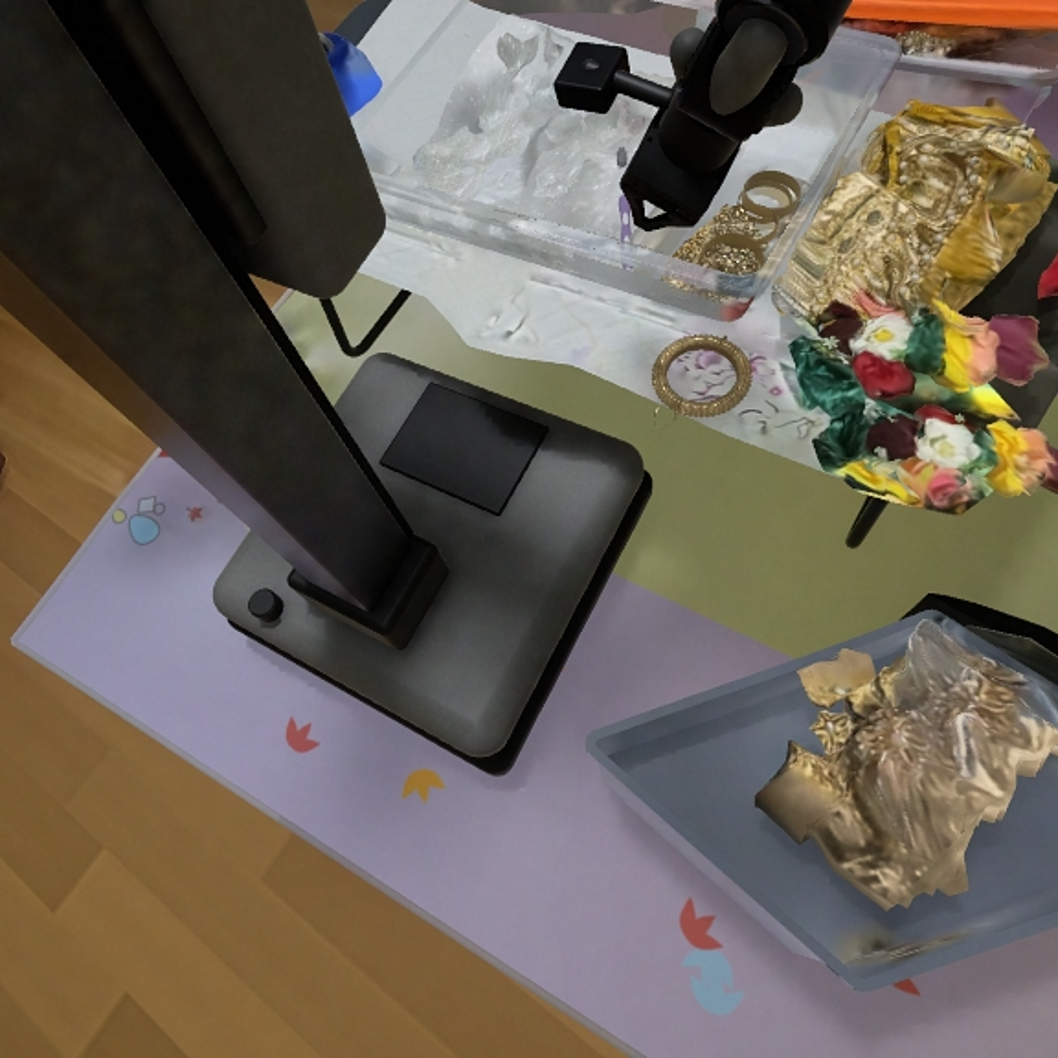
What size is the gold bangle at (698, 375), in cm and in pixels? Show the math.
True size ~ 10.1 cm
Opposite edges: (652, 375), (752, 375)
Size in the image = 752 - 652 = 100 px
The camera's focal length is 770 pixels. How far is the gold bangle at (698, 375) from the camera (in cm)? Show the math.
Distance = focal length * true size / size in the image = 770 * 10.1 / 100 = 77.8 cm
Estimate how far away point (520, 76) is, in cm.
99.2
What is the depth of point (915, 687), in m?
0.741
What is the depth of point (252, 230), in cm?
50.0
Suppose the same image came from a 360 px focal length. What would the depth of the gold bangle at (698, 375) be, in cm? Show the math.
Distance = focal length * true size / size in the image = 360 * 10.1 / 100 = 36.4 cm
